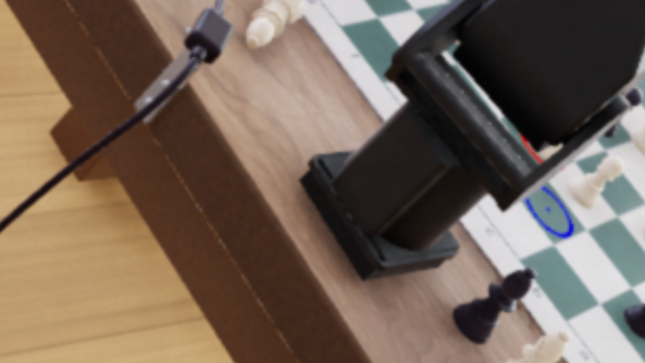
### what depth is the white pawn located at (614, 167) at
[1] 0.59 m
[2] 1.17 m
2

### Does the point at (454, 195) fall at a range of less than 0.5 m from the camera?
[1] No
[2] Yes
1

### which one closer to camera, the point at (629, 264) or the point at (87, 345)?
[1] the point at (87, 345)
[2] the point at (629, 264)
2

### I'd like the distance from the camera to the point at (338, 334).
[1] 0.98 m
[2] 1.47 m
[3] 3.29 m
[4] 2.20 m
1

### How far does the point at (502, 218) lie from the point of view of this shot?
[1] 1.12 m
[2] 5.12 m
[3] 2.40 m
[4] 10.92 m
1

